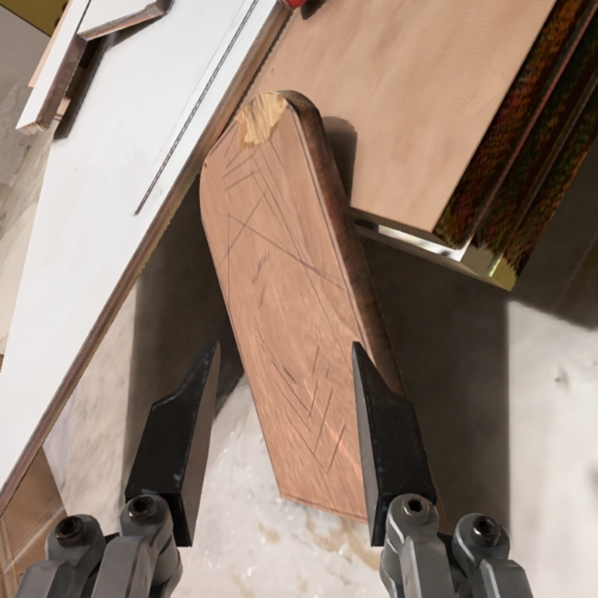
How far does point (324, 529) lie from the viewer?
37.8 centimetres

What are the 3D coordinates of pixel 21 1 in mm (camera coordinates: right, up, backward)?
(-853, 913, -1630)

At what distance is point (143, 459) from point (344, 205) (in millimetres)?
182

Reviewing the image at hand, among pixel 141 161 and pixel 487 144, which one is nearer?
pixel 487 144

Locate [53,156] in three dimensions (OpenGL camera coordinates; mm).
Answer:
(-339, 196, -731)

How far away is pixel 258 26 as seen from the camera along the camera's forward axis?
0.39 meters

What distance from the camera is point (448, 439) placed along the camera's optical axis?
0.33 meters

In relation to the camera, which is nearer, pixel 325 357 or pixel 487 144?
pixel 487 144

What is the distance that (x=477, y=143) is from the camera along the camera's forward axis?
0.23m

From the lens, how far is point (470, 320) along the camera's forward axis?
1.153 feet

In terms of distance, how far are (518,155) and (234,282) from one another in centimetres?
21.3

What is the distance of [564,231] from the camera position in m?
0.33

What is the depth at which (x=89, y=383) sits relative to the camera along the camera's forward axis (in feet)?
2.49

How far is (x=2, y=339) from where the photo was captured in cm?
119.5

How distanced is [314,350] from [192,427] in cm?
18.6

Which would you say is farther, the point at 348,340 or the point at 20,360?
the point at 20,360

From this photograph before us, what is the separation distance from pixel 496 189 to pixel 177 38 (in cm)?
40.5
